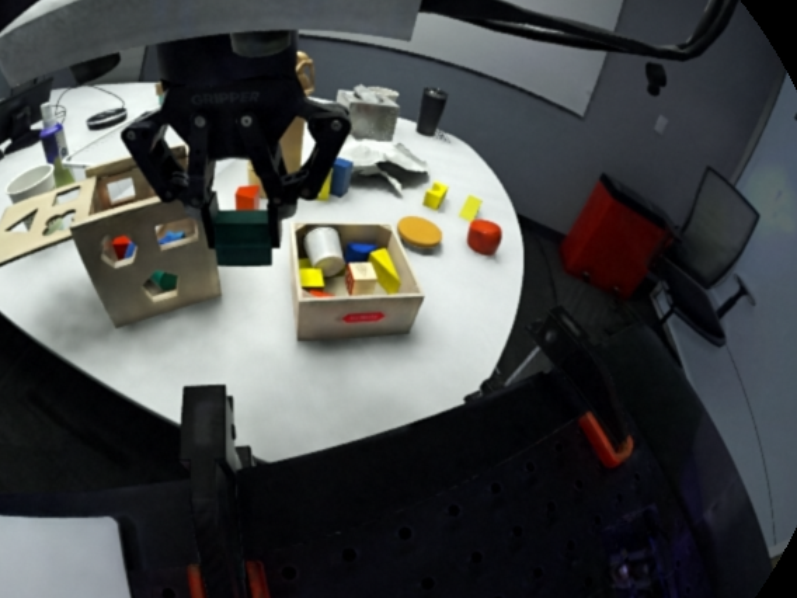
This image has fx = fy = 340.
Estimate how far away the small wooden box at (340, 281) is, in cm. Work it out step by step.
Real size ≈ 13.9 cm
Edge pixels: (290, 281), (419, 281)
Size in pixels = 419 − 290 = 129 px
Depth = focal length × real size / size in pixels = 340 × 13.9 / 129 = 36.6 cm
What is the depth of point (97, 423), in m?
0.855
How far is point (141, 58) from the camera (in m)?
1.159
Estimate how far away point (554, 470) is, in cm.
14.7
